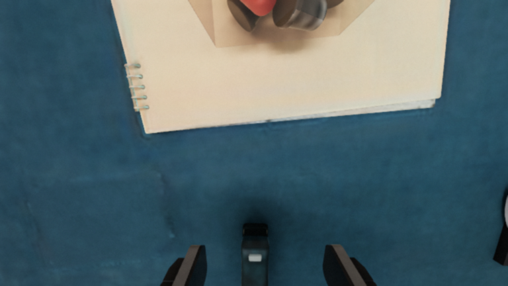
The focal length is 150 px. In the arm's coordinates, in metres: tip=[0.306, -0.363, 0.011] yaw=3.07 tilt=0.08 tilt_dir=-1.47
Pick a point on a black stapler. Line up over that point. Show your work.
Black stapler: pixel (258, 275)
Spot straight below the gripper: (260, 184)
Offset right in the picture ~ -0.003 m
Offset up in the picture ~ -0.070 m
Picture right, in the arm's axes = (cos(yaw), sin(yaw)) = (cos(3.07), sin(3.07)) = (-0.997, 0.072)
Picture up, in the arm's axes = (-sin(yaw), cos(yaw)) = (-0.072, -0.997)
Move = offset right * picture right + offset up * picture up = -0.003 * (-0.997, 0.072) + (-0.070) * (-0.072, -0.997) = (0.008, 0.070) m
New position = tip + move = (0.306, -0.363) + (0.008, 0.070) = (0.314, -0.293) m
Distance to move = sqrt(0.008**2 + 0.070**2) = 0.070 m
Lined up already (within 0.02 m)? 0.070 >= 0.02, so no
